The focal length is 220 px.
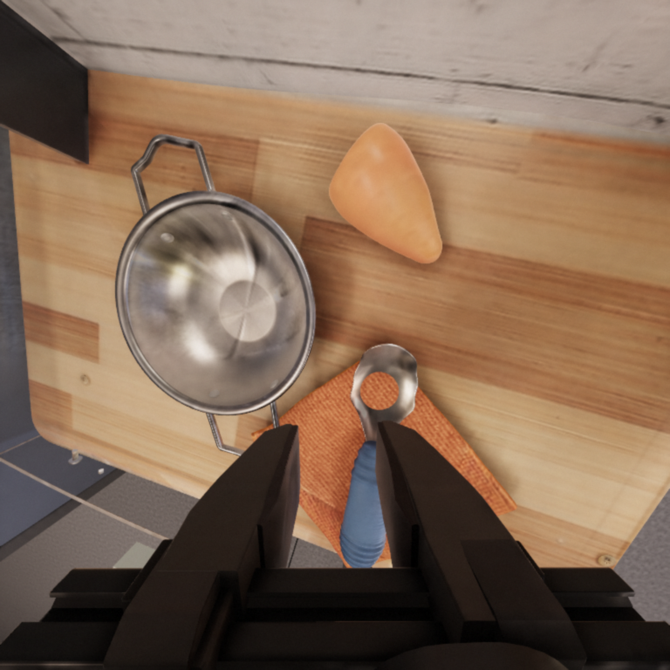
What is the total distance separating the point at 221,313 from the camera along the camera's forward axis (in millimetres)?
126

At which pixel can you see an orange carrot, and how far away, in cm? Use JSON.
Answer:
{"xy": [403, 211], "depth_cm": 7.9}

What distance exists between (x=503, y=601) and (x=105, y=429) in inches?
9.27

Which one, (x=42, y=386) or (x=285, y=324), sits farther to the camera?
(x=42, y=386)

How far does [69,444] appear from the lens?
0.561 ft

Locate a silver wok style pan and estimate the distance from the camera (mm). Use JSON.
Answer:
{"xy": [213, 312], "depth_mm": 126}

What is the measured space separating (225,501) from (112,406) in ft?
0.58

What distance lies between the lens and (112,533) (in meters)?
1.12

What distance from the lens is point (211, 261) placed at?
11.7 cm

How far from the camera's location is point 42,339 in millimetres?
156

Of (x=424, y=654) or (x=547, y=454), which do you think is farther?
(x=547, y=454)

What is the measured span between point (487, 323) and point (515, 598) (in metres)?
0.10

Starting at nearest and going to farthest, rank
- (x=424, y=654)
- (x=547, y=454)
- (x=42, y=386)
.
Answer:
1. (x=424, y=654)
2. (x=547, y=454)
3. (x=42, y=386)

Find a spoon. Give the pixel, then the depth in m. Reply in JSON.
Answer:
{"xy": [362, 545], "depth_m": 0.110}

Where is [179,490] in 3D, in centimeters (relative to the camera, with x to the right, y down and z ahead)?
(-11.4, 11.4, 15.9)

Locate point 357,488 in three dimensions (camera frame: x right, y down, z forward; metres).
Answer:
(0.011, 0.075, 0.107)

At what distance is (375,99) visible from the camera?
9.7cm

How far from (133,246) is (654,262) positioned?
0.22 m

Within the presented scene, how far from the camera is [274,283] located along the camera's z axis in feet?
0.38

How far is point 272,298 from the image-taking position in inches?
4.72
